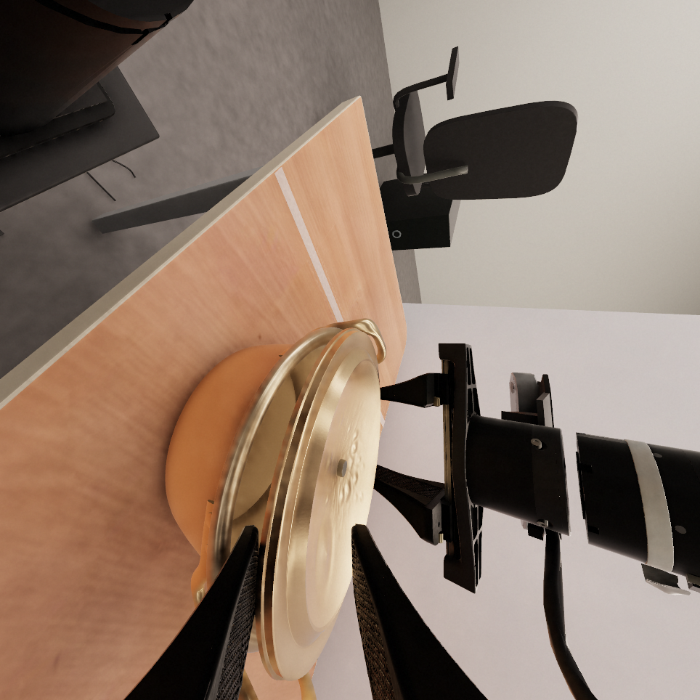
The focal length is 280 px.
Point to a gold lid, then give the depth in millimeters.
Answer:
[314,563], 145 millimeters

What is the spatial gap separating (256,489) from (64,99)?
0.797 feet

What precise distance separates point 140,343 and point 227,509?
88mm

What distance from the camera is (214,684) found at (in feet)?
0.231

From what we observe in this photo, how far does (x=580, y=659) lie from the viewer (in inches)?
14.44

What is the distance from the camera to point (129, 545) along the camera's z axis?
0.144 m

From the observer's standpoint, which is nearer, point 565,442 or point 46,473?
point 46,473

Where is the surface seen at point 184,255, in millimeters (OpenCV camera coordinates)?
(-97, -56, 139)

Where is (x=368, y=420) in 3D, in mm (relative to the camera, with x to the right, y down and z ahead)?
(7, 46, 228)

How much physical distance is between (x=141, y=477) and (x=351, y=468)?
0.417ft

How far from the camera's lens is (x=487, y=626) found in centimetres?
38.7

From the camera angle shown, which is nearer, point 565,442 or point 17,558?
point 17,558

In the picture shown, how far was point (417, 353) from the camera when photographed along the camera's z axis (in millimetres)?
615

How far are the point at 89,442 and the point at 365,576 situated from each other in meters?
0.124

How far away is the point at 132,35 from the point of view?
0.146 feet

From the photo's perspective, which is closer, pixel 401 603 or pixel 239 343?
pixel 401 603

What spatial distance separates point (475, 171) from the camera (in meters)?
1.368

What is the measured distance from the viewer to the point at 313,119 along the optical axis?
135.8 centimetres
